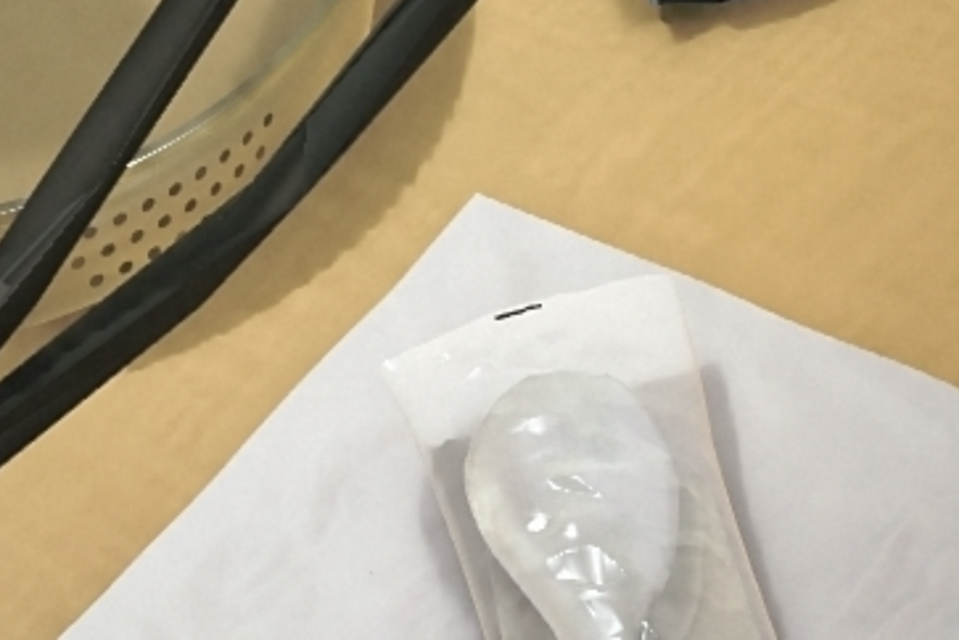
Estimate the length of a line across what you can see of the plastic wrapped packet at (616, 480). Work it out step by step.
True size ≈ 4.6 cm
Opposite edges: (449, 528), (715, 452)
Apparent size = √((715 − 449)² + (528 − 452)²) = 277 px
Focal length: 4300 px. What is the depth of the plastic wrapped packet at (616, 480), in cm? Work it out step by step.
Depth = focal length × true size ÷ apparent size = 4300 × 4.6 ÷ 277 = 71.4 cm
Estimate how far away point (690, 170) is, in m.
0.795
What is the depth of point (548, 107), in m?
0.812
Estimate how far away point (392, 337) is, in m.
0.765
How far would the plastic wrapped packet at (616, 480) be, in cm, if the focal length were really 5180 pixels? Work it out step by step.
Depth = focal length × true size ÷ apparent size = 5180 × 4.6 ÷ 277 = 86.0 cm
